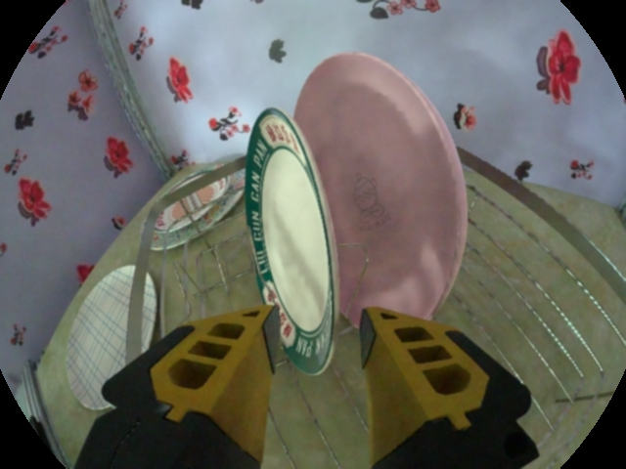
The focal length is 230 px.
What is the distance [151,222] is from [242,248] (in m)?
0.130

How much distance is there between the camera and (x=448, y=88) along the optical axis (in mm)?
255

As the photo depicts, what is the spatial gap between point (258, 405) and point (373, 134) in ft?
0.509

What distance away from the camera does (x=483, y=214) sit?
0.262 m

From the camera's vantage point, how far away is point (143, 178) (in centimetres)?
55.5

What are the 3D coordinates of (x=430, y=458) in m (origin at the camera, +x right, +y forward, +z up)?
(0.020, 0.023, -0.039)

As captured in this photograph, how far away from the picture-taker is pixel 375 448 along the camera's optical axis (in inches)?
2.04

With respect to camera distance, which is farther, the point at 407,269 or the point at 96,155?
the point at 96,155

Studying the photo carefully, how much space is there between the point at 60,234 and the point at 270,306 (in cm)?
65.6

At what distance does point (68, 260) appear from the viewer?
1.188 ft

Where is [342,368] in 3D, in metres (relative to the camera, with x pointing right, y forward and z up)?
(0.026, 0.182, -0.118)

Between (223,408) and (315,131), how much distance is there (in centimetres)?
21.5

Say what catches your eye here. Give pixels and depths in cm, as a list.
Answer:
- wire dish rack (149, 226): 20.1 cm
- white plate (303, 278): 14.8 cm

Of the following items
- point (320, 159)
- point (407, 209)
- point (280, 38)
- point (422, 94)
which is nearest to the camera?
point (422, 94)

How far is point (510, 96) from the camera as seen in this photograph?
0.700ft

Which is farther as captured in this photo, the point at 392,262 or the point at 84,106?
the point at 84,106

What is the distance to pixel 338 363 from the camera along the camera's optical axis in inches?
7.31

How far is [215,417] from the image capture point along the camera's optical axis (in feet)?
0.104
